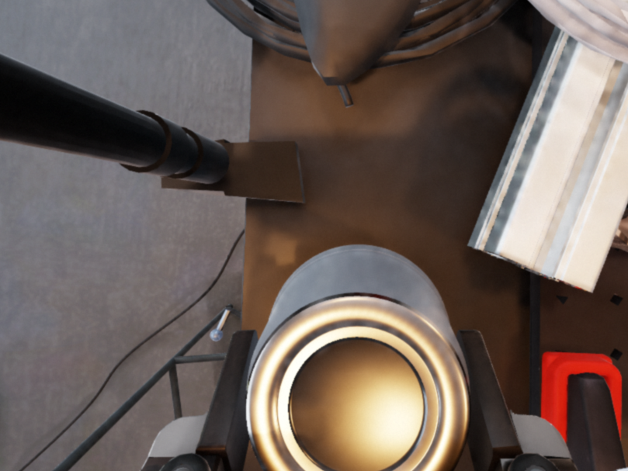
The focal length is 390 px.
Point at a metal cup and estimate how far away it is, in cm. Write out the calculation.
Location: (338, 377)
Edges: (247, 385), (469, 385)
Size in the image = 469 - 247 = 222 px
Physical size ≈ 5.5 cm
Depth = focal length × physical size / size in the image = 390 × 5.5 / 222 = 9.7 cm
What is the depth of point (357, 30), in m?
0.154
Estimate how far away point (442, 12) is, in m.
0.182
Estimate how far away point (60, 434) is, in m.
0.926
